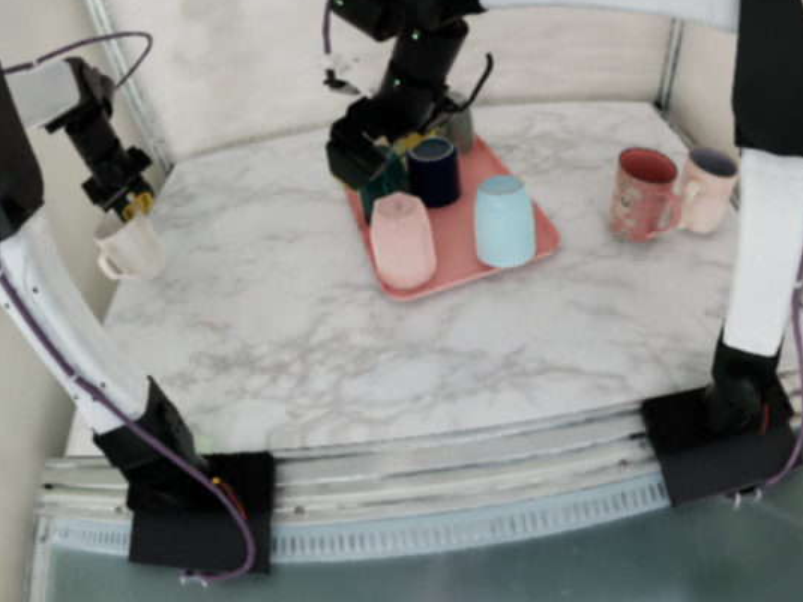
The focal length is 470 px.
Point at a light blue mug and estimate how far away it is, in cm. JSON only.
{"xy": [505, 215], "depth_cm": 57.2}
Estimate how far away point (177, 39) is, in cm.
72.1
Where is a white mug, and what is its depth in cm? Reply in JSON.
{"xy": [138, 258], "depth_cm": 57.8}
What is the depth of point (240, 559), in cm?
40.4
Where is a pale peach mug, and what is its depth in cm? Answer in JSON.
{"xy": [695, 182], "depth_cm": 59.1}
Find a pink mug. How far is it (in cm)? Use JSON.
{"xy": [392, 218], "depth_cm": 55.1}
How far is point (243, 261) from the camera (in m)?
0.69
